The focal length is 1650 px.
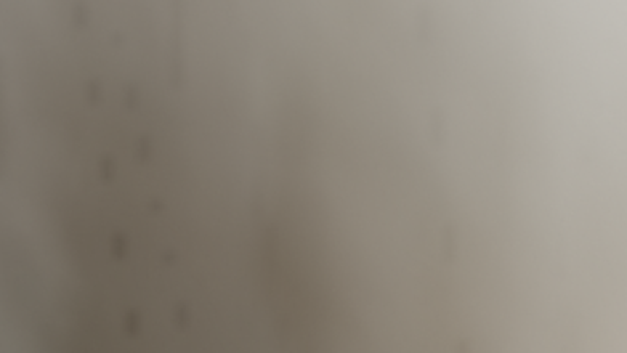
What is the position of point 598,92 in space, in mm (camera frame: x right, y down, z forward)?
(40, -12, 232)

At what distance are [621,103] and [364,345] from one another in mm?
50

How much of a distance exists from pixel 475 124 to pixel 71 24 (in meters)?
0.059

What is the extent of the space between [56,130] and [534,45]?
66 mm

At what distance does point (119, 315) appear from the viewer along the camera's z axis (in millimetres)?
222

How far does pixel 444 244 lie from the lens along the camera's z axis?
23.4 cm

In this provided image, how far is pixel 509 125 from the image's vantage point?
0.752ft

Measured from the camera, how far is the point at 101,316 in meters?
0.222

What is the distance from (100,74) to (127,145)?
11 millimetres

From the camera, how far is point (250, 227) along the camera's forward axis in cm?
22.3

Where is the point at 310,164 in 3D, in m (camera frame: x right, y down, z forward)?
(0.000, -0.002, 0.222)

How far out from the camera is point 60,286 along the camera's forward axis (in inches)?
8.58

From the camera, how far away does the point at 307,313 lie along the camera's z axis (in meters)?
0.231

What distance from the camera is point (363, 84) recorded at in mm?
220

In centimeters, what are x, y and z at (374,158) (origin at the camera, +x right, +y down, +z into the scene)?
(0.8, -0.3, 22.5)

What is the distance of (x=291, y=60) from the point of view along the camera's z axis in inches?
8.47
